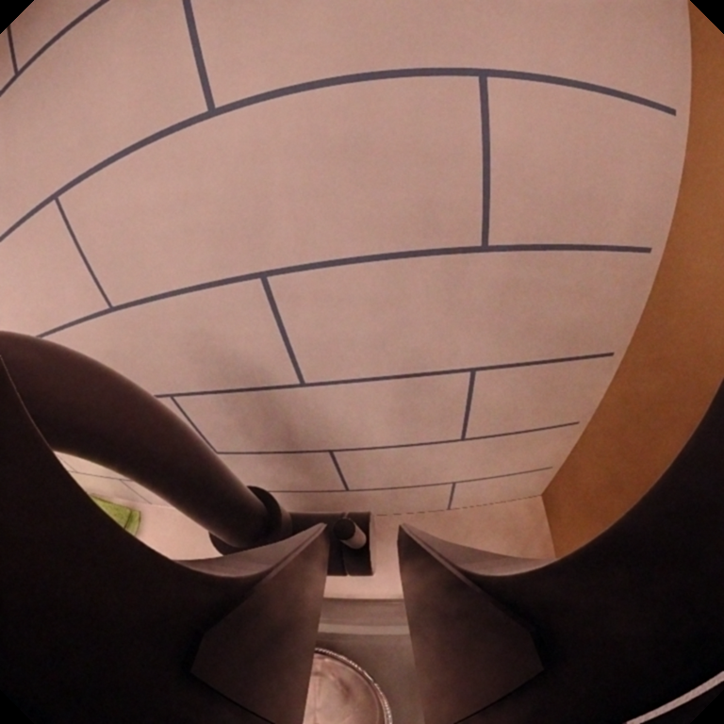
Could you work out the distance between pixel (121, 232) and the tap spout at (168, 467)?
2.3 inches

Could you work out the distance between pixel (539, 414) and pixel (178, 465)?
4.5 inches

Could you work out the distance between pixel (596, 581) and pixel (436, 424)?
3.8 inches

